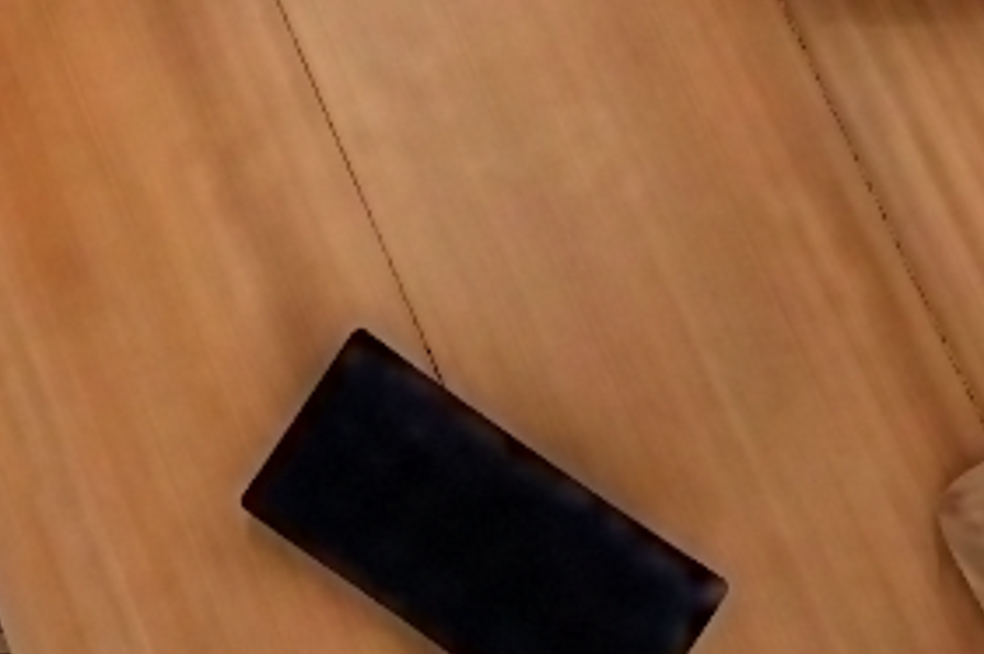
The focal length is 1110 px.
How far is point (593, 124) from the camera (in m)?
0.352
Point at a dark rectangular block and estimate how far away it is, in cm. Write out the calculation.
Position in the image: (435, 540)
Edge pixels: (424, 632), (545, 458)
Apparent span = sqrt((545 - 424)^2 + (632 - 458)^2) = 212 px
Real span: about 5.9 cm
Distance = focal length * real span / apparent span = 1110 * 5.9 / 212 = 30.9 cm
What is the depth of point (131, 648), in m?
0.331
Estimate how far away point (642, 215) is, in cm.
34.9
